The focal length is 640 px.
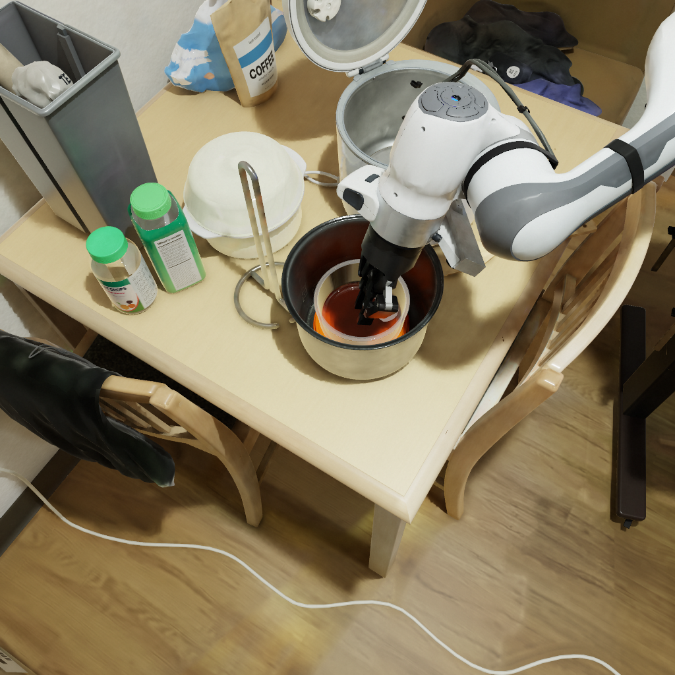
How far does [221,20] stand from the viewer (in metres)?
1.15

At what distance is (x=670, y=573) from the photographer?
5.235 feet

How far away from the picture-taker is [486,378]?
1.02 metres

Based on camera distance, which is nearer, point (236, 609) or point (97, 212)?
point (97, 212)

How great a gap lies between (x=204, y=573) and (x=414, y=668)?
1.863ft

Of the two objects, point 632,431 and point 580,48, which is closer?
point 632,431

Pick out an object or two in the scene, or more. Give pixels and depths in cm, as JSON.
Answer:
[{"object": "black cloth", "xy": [47, 386], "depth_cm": 91.6}, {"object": "brown paper pouch", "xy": [240, 37], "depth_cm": 120.4}, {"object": "green lidded bottle", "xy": [178, 242], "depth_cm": 100.5}]

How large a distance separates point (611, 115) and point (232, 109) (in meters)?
1.07

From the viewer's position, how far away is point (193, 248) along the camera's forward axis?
3.406ft

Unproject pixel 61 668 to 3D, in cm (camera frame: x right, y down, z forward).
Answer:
(-66.4, 79.8, 153.2)

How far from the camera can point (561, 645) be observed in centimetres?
152.6

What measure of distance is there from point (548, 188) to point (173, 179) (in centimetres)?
81.1

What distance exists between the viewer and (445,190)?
69.6 centimetres

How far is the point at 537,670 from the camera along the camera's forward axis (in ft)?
4.93

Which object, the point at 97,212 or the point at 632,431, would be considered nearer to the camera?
the point at 97,212

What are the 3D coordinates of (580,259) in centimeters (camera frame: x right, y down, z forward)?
(49.7, -16.0, 130.2)

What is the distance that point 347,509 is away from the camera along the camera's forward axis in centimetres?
169.5

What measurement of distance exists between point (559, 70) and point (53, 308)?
1.38 metres
